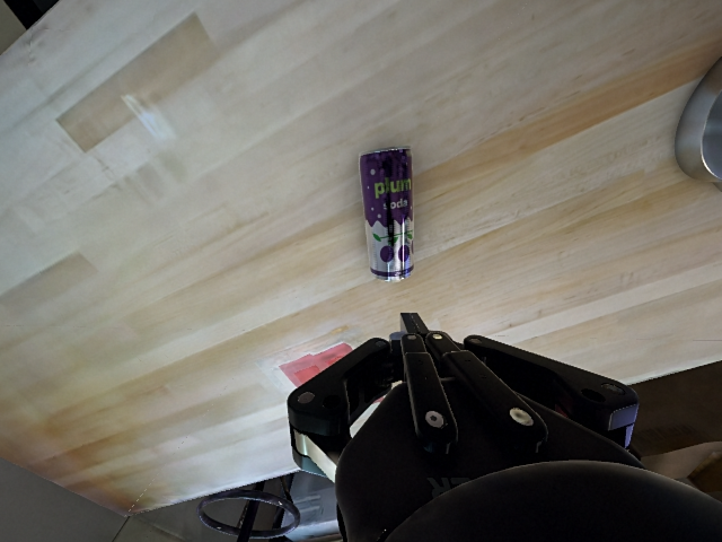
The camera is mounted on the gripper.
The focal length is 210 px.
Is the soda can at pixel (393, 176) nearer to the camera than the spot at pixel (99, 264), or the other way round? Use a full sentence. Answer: Of the spot at pixel (99, 264) and the soda can at pixel (393, 176), the lower depth value goes to the soda can at pixel (393, 176).
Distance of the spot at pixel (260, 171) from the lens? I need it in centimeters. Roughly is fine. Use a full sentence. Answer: The camera is separated from the spot at pixel (260, 171) by 24cm.
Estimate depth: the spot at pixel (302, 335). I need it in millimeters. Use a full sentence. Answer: The camera sees the spot at pixel (302, 335) at a depth of 337mm.
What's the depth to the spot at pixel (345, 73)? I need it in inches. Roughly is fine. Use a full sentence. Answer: Along the camera's viewing axis, the spot at pixel (345, 73) is 8in out.
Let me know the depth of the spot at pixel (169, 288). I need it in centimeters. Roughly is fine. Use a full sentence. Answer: The spot at pixel (169, 288) sits 30cm from the camera.
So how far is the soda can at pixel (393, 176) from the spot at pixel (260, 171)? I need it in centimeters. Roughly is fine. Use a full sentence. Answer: From the soda can at pixel (393, 176) to the spot at pixel (260, 171) it is 15cm.
